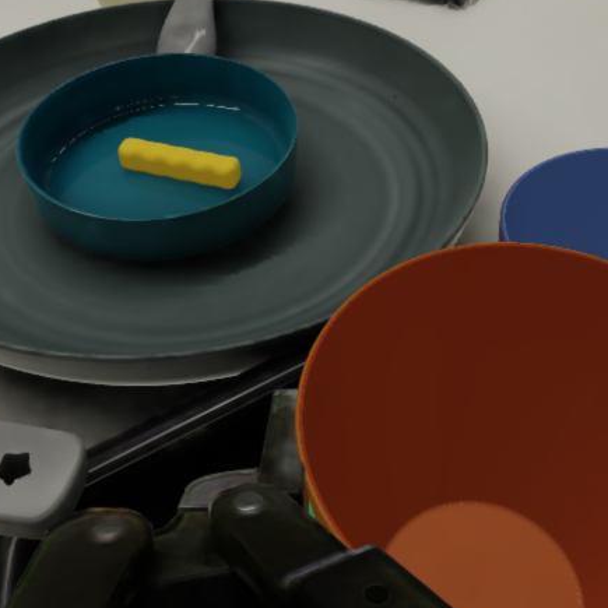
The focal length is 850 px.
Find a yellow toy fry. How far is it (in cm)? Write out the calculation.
Location: (164, 161)
Opposite edges: (119, 151), (240, 174)
Apparent size = √((240 - 119)² + (174 - 151)²) = 123 px
Real size ≈ 5.3 cm
Distance from the camera = focal length × real size / apparent size = 850 × 5.3 / 123 = 36.6 cm
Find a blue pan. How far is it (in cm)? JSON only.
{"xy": [144, 225], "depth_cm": 30.8}
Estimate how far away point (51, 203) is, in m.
0.316
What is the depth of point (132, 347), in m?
0.292
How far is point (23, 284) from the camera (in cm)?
31.8
